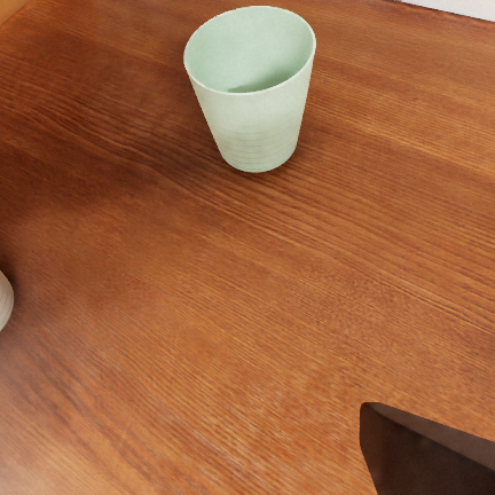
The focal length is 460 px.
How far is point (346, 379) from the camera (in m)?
0.251
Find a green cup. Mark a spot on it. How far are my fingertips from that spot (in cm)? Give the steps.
Where the fingertips would meet: pixel (170, 427), depth ≈ 10.6 cm
Green cup: pixel (249, 115), depth ≈ 26.5 cm
Ahead = object depth - fingertip depth = 26.5 - 10.6 = 15.9 cm
Right of the fingertips ≈ 3.2 cm
Down from the fingertips ≈ -11.6 cm
Straight-line distance = √(ahead² + right² + down²) = √(15.9² + 3.2² + (-11.6)²) = 19.9 cm
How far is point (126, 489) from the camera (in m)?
0.242
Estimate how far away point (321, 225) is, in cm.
30.0
